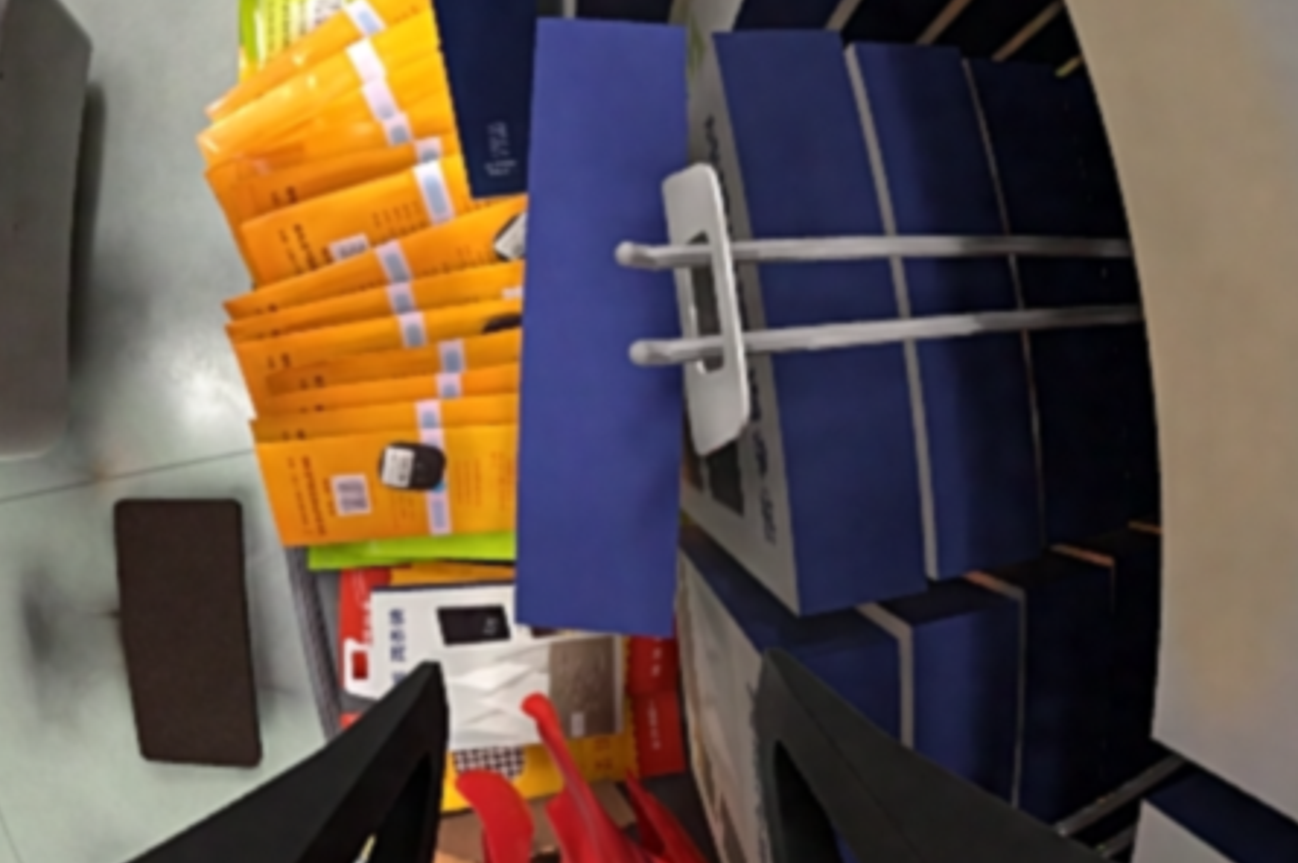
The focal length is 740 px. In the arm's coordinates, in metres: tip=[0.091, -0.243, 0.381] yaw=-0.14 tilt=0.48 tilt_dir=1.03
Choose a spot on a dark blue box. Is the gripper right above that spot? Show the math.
Dark blue box: at (599, 164)
Where the gripper would land: (484, 492)
Gap right in the picture ≈ 0.004 m
Gap up in the picture ≈ 0.094 m
Picture right, in the arm's axes = (cos(yaw), sin(yaw)) = (cos(-0.14), sin(-0.14)) = (0.990, -0.140)
Picture up, in the arm's axes = (-sin(yaw), cos(yaw)) = (0.140, 0.990)
Move = gap right × picture right + gap up × picture up = 0.004 × (0.990, -0.140) + 0.094 × (0.140, 0.990) = (0.017, 0.092) m
New position = tip + move = (0.091, -0.243) + (0.017, 0.092) = (0.108, -0.151) m
Distance to move = √(0.017² + 0.092²) = 0.094 m
Lined up (within 0.02 m)? 0.094 ≥ 0.02, so no
